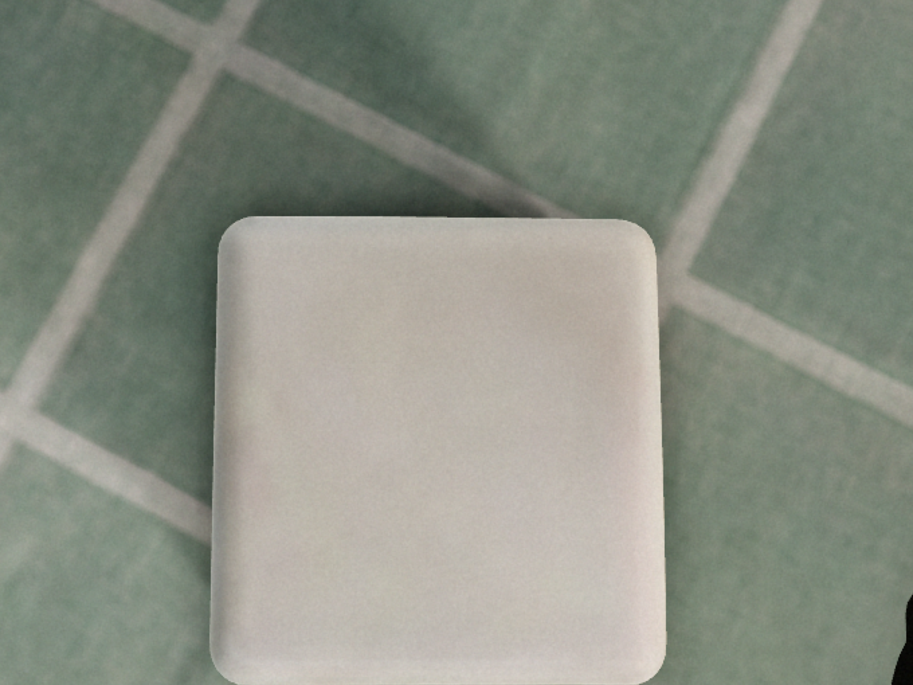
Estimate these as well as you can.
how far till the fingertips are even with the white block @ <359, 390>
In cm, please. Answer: 2.5
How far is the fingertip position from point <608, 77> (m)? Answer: 0.071
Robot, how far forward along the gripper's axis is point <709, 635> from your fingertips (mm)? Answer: 34
